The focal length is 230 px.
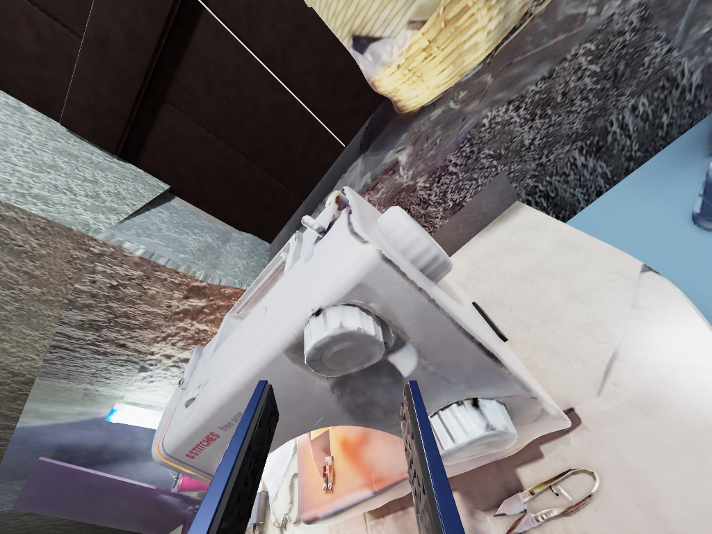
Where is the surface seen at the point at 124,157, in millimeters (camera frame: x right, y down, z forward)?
(-416, -197, 406)

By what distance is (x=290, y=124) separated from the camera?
16.85 inches

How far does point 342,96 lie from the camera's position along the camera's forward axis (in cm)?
41.9

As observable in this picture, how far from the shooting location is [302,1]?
0.341 metres

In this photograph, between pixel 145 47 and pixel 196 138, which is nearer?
pixel 145 47

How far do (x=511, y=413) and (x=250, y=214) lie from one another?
1.780 ft

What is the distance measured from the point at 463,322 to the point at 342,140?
45.0cm

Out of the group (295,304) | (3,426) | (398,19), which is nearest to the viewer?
(295,304)

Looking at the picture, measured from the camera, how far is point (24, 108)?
0.339m

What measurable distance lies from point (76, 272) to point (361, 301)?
1.369 ft

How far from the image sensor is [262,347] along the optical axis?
149 millimetres

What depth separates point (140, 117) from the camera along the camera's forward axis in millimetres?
380

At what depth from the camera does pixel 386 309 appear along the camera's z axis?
12.3 cm

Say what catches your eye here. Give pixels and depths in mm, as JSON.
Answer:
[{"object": "metal thread snips", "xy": [506, 507], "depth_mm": 224}, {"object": "lit tube lamp", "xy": [144, 420], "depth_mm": 471}]

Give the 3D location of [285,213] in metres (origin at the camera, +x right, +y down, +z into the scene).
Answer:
(-0.164, -0.124, 0.526)

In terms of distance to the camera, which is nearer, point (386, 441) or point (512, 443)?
point (512, 443)

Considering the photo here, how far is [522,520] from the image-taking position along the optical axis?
21.4 cm

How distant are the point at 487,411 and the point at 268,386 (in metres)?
0.144
